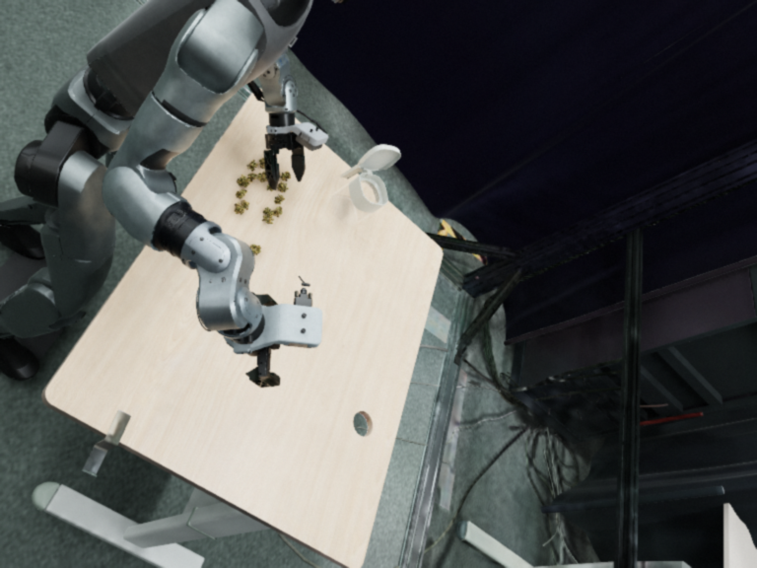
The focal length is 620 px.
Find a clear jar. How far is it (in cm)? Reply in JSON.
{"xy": [371, 188], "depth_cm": 136.5}
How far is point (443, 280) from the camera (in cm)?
256.7
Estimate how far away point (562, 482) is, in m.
2.633
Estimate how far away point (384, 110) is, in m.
2.508
